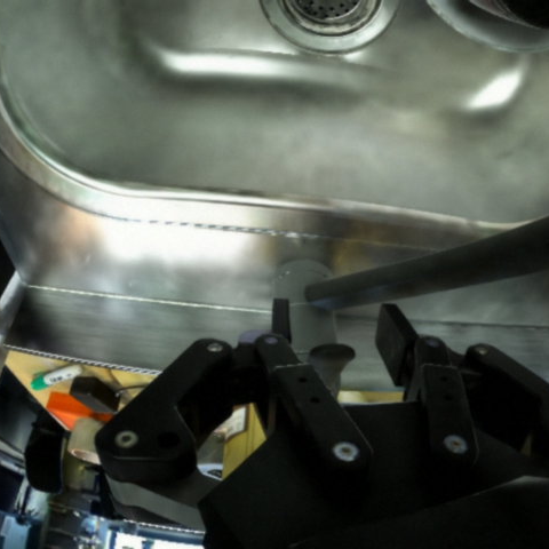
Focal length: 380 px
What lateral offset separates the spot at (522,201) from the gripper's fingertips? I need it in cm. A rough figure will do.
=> 16 cm right.
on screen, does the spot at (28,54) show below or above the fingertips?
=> Above.
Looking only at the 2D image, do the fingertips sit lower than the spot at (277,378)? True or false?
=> False.
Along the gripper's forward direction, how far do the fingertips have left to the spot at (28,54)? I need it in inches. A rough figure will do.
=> 2 in.
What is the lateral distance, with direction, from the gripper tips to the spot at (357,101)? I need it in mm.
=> 46 mm right.
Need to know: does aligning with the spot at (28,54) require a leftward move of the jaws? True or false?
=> True.
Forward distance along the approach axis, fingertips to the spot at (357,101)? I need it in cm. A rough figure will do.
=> 18 cm.
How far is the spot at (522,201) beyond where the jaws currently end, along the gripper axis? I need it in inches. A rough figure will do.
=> 4 in.
